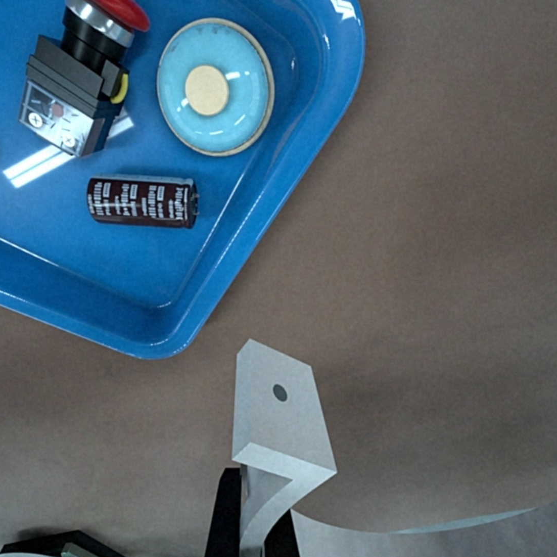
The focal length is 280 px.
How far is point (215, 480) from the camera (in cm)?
38.9
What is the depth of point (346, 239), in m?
0.213
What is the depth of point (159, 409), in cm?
31.4
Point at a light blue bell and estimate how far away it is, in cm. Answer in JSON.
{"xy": [222, 57], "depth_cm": 13.0}
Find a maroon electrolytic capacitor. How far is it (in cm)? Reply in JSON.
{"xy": [137, 198], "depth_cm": 16.3}
